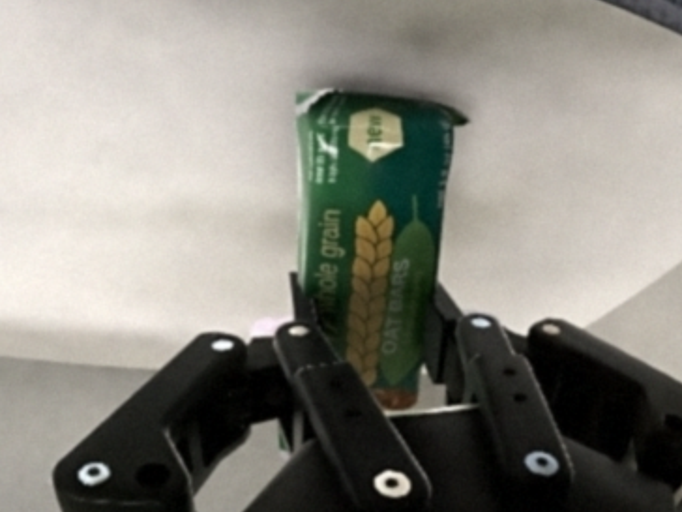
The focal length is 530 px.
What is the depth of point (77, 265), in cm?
23.5
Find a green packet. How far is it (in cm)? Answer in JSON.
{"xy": [383, 210], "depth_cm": 13.7}
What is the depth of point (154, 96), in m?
0.147
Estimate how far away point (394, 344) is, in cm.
15.4
